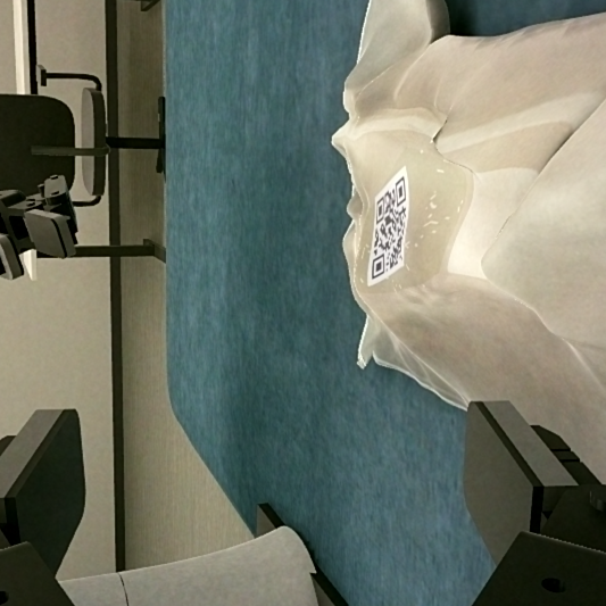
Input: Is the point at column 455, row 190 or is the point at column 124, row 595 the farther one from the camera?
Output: Between the point at column 455, row 190 and the point at column 124, row 595, the more distant from the lens is the point at column 124, row 595.
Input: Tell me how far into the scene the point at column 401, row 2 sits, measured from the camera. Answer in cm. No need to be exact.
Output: Seen from the camera, the point at column 401, row 2 lies at a depth of 40 cm.
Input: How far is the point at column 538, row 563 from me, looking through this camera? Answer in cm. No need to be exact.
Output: The point at column 538, row 563 lies at roughly 8 cm from the camera.
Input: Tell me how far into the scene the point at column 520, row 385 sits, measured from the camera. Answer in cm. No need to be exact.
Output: From the lens, the point at column 520, row 385 is about 31 cm away.
